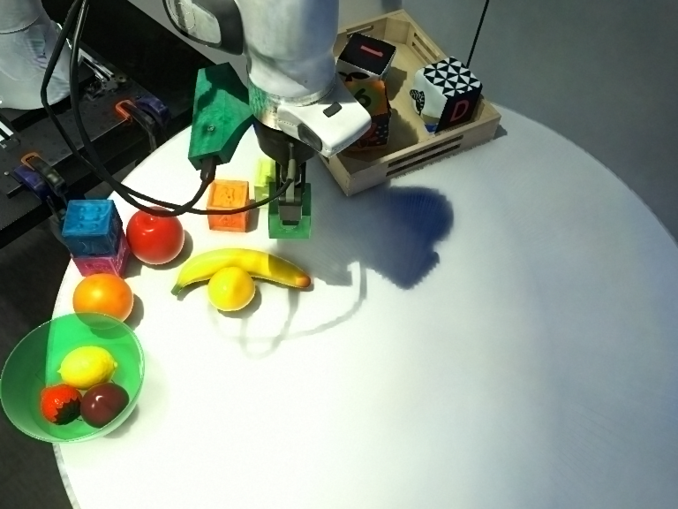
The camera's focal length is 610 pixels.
The patterned block @ <441, 88> lies at roughly ninety-six centimetres from the camera.
In the depth comparison of the yellow banana @ <273, 265> and the spot at <665, 3>, the closer one is the yellow banana @ <273, 265>.
The camera's distance to the blue cube @ <93, 218> comes out to seventy-five centimetres.
Seen from the camera, the toy apple @ <151, 232> lies at a depth of seventy-nine centimetres.
